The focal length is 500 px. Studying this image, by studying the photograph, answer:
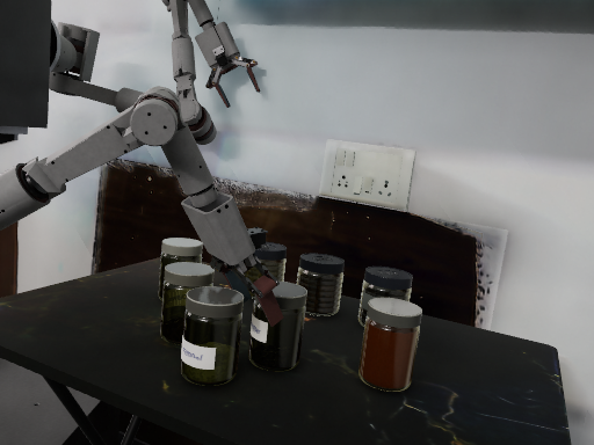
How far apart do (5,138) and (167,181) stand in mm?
513

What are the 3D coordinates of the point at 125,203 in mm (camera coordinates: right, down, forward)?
(-532, -60, 1568)

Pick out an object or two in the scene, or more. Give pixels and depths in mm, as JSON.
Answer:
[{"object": "white wall socket", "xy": [396, 166], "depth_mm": 1193}, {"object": "clear fennel jar", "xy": [201, 365], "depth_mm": 650}, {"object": "orange spice jar", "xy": [383, 359], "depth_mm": 692}]

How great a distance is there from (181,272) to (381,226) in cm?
61.1

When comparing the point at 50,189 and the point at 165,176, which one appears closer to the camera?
the point at 50,189

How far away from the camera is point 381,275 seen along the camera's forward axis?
923 millimetres

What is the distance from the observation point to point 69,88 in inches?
50.57

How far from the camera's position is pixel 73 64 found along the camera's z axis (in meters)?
1.261

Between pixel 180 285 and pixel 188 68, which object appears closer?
pixel 180 285

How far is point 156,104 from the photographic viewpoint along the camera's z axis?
0.504 metres

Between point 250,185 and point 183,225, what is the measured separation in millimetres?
255

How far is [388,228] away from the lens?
1.227 m

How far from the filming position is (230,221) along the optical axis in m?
0.620

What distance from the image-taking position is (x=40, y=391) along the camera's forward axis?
1.216 m

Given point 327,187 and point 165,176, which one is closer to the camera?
point 327,187

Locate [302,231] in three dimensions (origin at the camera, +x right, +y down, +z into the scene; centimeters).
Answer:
(1.4, 2.3, 132.4)

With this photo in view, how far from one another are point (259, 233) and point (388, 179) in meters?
0.598

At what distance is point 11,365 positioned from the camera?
1.321m
